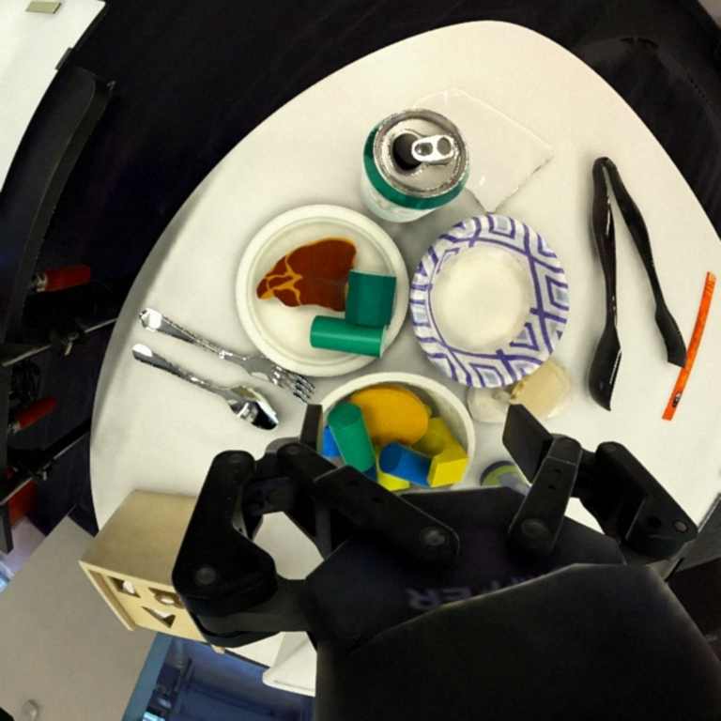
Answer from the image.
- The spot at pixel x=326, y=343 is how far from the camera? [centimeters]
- 29.2 cm
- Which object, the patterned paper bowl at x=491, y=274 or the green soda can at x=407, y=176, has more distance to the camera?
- the patterned paper bowl
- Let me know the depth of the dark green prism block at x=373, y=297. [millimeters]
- 271 mm
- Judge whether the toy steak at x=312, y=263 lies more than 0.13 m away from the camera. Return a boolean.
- true
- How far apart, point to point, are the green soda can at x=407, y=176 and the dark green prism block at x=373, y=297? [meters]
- 0.110 m
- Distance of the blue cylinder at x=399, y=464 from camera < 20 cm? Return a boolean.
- false
